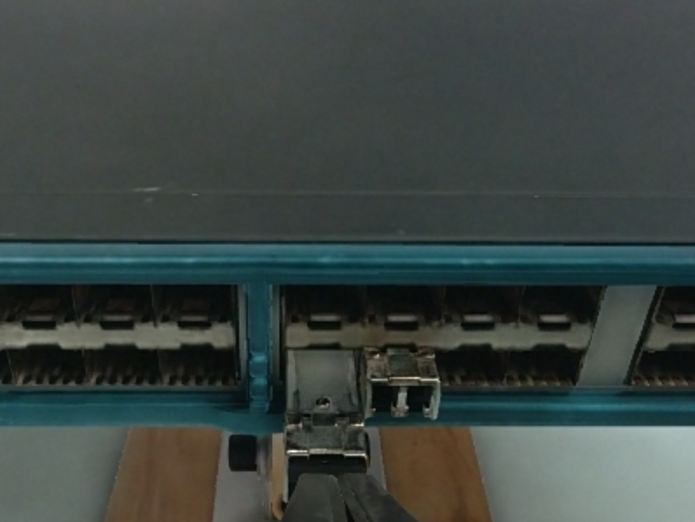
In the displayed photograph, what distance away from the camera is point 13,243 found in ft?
0.418

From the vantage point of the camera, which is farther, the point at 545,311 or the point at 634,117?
the point at 634,117

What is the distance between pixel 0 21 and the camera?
217 mm

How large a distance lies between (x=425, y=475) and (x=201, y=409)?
0.343 meters

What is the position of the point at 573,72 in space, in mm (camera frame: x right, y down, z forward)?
(60, -50, 203)

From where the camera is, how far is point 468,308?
146mm

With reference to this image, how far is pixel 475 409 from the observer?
153mm

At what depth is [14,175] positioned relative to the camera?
14.5 centimetres

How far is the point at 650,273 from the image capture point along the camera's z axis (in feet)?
0.444

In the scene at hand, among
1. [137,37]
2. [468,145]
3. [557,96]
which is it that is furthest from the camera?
[137,37]

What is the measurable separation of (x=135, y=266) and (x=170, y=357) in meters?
0.033

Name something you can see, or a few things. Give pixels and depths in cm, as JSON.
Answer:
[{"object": "silver small module", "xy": [414, 377], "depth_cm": 13.9}]

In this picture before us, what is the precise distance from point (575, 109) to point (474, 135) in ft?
0.101

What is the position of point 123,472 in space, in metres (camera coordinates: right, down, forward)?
(-0.138, 0.129, 0.462)

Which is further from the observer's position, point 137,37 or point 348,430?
point 137,37

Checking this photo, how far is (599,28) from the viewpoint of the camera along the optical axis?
23.3 cm

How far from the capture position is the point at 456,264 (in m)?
0.131

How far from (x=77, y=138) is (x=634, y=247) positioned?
4.46 inches
